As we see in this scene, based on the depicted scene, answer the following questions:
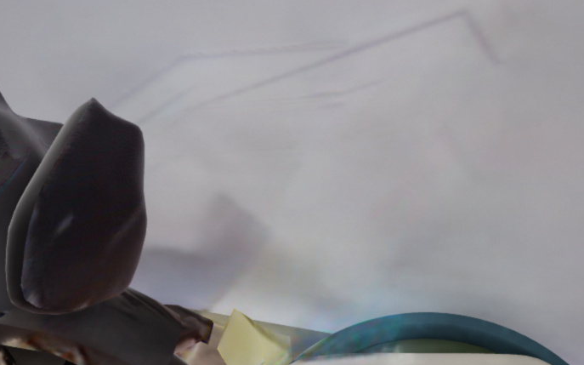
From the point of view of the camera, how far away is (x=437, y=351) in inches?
41.98

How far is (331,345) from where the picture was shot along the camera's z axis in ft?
3.485

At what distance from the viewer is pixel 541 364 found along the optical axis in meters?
1.014

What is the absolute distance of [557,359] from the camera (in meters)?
1.017

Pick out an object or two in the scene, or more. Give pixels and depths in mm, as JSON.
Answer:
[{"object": "covered tub", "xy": [469, 325], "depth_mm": 1060}]

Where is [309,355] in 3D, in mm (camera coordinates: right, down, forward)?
(20, 200, 1056)

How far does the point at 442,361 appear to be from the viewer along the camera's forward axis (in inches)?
40.29

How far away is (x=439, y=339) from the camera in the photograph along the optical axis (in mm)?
1082

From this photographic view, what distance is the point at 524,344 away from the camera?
1035 mm

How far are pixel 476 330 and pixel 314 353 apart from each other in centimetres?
18.9

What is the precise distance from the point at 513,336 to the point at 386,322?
0.144 m

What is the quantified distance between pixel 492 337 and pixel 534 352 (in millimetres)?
49

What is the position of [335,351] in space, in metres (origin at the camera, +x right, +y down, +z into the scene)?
(0.051, 0.198, 1.067)

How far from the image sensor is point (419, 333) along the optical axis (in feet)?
3.544
